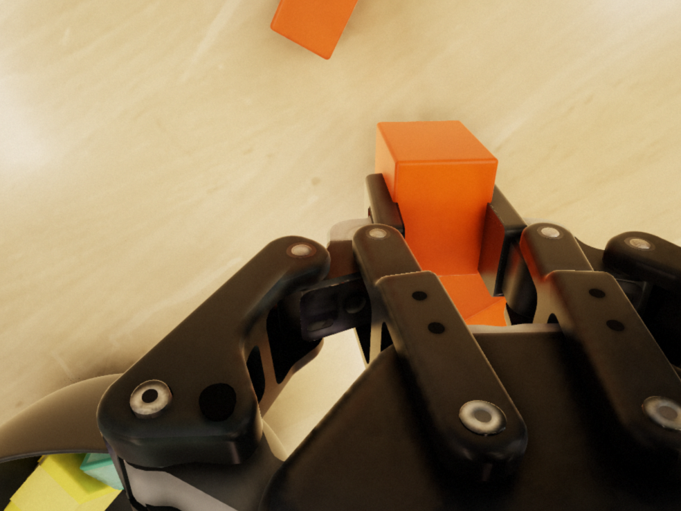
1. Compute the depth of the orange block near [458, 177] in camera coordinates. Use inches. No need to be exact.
That's 5 inches.
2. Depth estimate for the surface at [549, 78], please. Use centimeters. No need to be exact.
The depth is 18 centimeters.
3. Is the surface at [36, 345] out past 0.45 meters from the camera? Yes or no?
no
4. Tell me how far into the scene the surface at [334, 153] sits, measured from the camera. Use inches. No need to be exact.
Roughly 8 inches.
